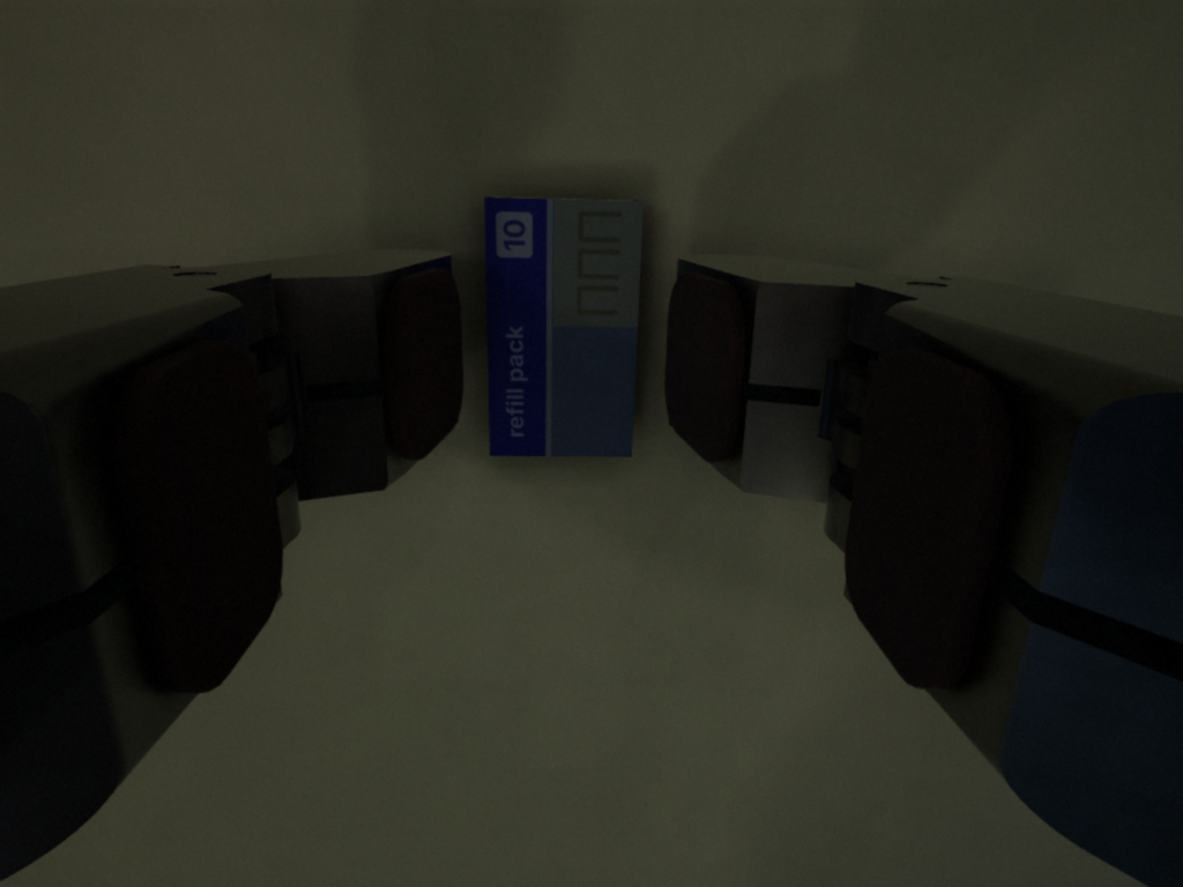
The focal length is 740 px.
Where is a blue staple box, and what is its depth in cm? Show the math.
Location: (543, 356)
Edges: (561, 456), (563, 199)
Apparent size = √((563 − 561)² + (456 − 199)²) = 257 px
True size ≈ 5.4 cm
Distance from the camera = focal length × true size ÷ apparent size = 740 × 5.4 ÷ 257 = 15.5 cm
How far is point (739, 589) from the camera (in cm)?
19.6
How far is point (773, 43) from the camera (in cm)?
15.3
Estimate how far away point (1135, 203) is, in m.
0.167
